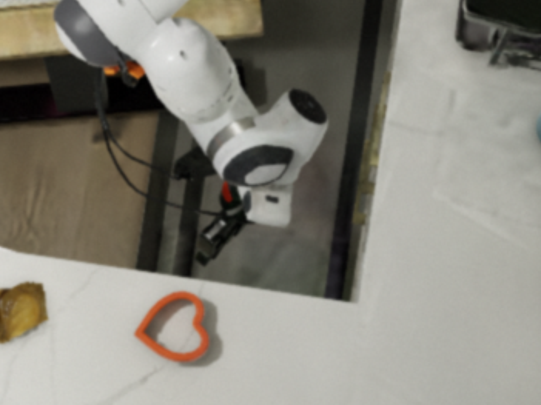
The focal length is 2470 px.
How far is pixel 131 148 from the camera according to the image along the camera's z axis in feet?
14.745

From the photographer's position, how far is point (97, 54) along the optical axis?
3.166 metres

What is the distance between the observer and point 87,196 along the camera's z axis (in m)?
4.478

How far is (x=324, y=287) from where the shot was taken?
175.34 inches

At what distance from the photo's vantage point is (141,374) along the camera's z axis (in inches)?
138.28

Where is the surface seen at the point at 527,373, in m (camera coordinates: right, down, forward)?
(0.367, 0.244, 3.525)

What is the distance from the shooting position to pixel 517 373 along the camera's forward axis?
3.524m

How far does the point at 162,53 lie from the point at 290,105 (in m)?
0.367

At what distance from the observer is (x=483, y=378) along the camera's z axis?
352.2 cm

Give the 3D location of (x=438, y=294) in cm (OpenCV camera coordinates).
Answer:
(24.1, 13.2, 354.0)

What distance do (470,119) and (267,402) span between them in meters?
0.507

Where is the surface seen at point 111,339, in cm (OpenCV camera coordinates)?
(-22.6, 19.6, 352.0)

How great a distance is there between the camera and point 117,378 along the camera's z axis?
3.511 metres

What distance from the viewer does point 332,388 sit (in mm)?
3515
